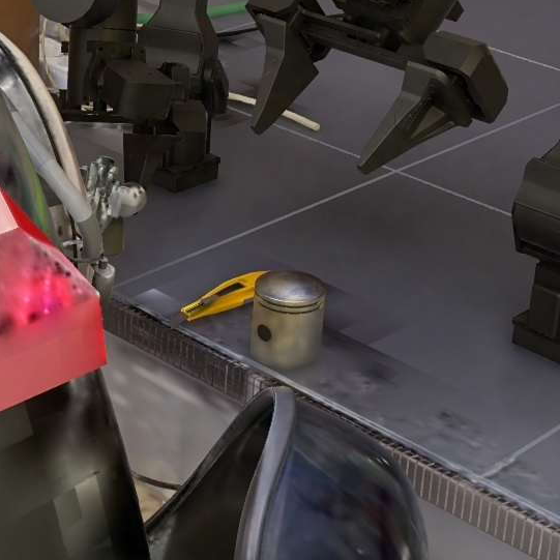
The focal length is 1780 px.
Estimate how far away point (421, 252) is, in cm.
166.8
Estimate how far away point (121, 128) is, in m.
1.92
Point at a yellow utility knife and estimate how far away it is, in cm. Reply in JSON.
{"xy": [244, 292], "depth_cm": 154.5}
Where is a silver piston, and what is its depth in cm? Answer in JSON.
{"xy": [274, 319], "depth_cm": 143.7}
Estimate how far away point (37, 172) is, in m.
1.15
